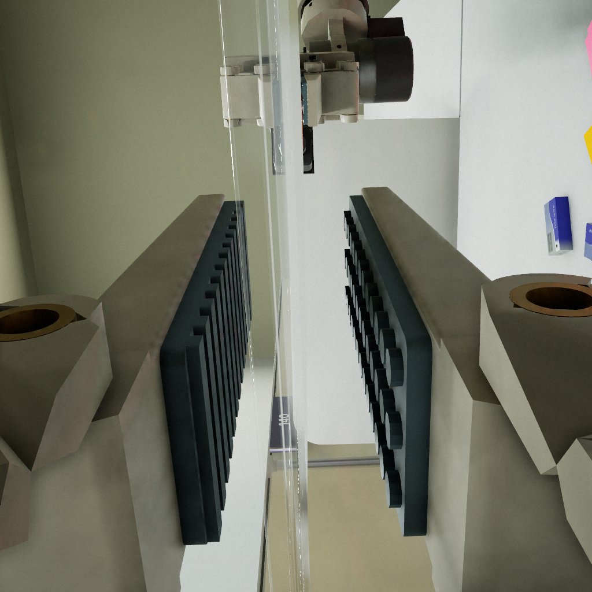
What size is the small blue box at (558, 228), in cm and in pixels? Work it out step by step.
Real size ≈ 5.6 cm
Edge pixels: (555, 197), (561, 255)
Size in the image = sqrt((561 - 555)^2 + (255 - 197)^2) = 58 px
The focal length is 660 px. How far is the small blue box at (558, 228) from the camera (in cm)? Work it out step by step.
Distance from the camera = focal length * real size / size in the image = 660 * 5.6 / 58 = 63.7 cm
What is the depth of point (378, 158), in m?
1.020
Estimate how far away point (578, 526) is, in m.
0.027
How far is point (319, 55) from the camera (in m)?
0.403
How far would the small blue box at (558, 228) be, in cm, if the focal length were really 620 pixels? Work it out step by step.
Distance from the camera = focal length * real size / size in the image = 620 * 5.6 / 58 = 59.9 cm
